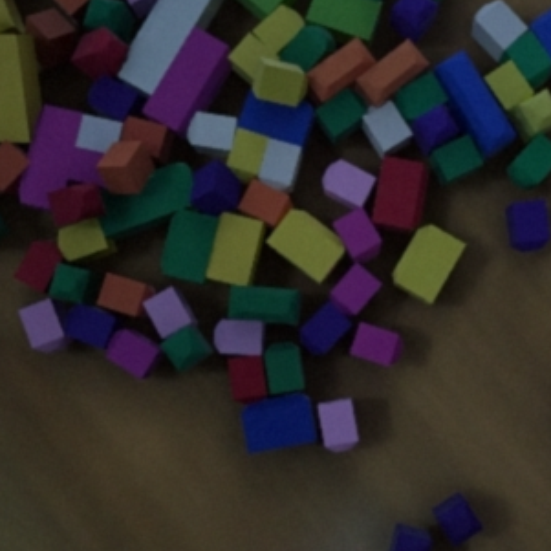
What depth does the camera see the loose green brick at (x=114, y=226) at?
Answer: The depth is 7.3 inches.
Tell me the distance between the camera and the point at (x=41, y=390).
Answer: It's about 7.6 inches away.
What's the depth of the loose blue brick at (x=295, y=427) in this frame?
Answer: It's roughly 7.0 inches from the lens.
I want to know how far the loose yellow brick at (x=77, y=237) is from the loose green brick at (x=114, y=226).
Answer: Close to 0.4 inches.
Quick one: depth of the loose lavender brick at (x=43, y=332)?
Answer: 7.3 inches, roughly.
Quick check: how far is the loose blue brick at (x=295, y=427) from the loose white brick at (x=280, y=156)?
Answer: About 2.5 inches apart.
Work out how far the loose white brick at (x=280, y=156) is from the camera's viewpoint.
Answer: It's 7.2 inches away.
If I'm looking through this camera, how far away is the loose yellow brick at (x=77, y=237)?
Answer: About 7.3 inches.
